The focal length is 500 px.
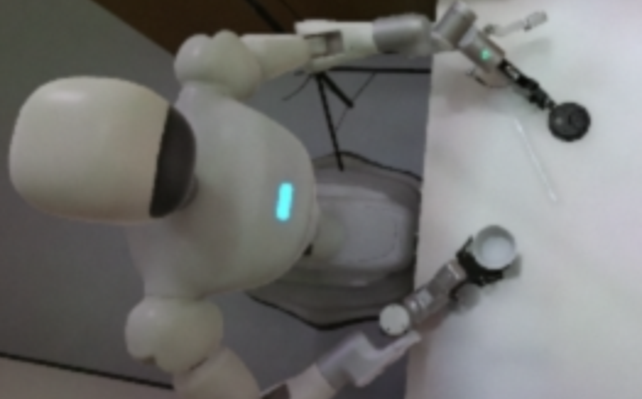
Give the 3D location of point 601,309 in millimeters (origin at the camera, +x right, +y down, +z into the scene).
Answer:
(567, 225, 955)

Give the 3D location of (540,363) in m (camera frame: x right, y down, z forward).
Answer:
(0.448, 0.336, 0.984)

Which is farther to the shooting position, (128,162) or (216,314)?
(216,314)

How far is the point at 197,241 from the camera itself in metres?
0.846

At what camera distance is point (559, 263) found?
1.001 m

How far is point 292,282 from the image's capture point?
1824 mm

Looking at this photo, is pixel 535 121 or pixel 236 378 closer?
pixel 236 378

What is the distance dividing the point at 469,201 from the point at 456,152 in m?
0.119

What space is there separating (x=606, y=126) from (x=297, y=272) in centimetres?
107.5

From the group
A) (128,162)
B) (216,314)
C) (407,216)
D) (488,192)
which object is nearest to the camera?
(128,162)

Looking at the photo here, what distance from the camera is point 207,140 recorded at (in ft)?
2.854

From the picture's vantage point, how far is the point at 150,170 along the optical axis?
23.89 inches

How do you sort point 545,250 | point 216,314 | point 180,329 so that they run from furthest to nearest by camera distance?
point 545,250
point 216,314
point 180,329

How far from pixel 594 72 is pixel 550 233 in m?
0.376

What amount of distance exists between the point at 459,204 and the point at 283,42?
0.510 m

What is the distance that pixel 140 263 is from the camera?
88.0 centimetres

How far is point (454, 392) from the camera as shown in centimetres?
104.1

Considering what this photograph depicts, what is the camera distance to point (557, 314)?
986 millimetres

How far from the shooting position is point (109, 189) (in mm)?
585

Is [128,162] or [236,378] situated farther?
[236,378]

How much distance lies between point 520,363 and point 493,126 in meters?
0.519

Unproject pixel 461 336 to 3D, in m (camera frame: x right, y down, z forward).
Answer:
(0.303, 0.294, 1.055)

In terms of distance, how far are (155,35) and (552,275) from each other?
173.6cm
